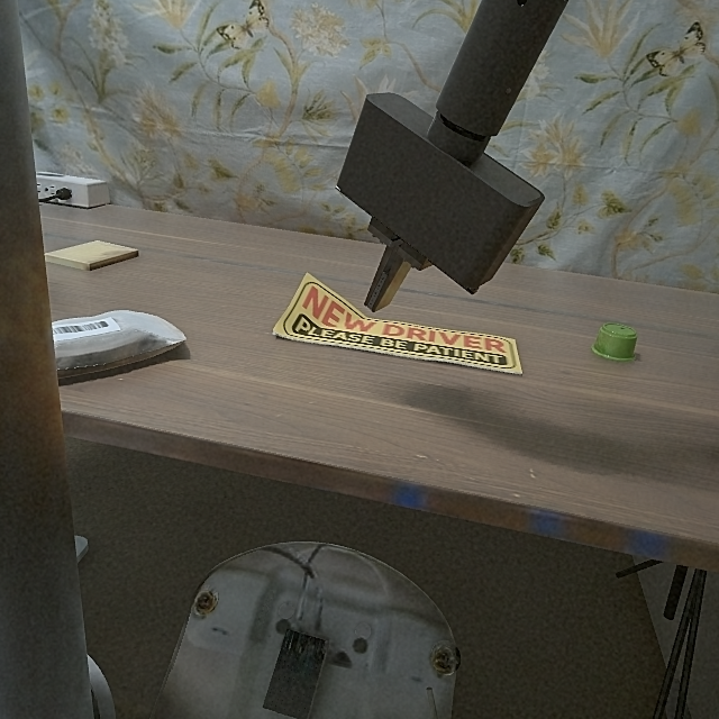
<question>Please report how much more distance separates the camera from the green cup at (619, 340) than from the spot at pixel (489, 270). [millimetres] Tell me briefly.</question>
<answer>Just about 261 millimetres.</answer>
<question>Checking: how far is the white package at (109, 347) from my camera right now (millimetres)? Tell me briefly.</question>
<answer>Around 546 millimetres.</answer>
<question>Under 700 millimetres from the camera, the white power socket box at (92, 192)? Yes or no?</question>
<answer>No</answer>
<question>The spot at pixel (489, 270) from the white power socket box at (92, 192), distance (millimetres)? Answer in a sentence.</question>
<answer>My estimate is 955 millimetres.</answer>
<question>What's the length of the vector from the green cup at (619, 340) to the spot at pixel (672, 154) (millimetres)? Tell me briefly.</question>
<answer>494 millimetres</answer>
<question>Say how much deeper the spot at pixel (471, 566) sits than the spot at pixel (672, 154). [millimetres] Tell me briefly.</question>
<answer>Close to 622 millimetres.</answer>
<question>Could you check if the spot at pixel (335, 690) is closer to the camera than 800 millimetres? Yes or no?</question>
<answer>No</answer>
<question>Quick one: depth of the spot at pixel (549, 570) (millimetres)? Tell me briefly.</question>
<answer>Approximately 1650 millimetres.</answer>
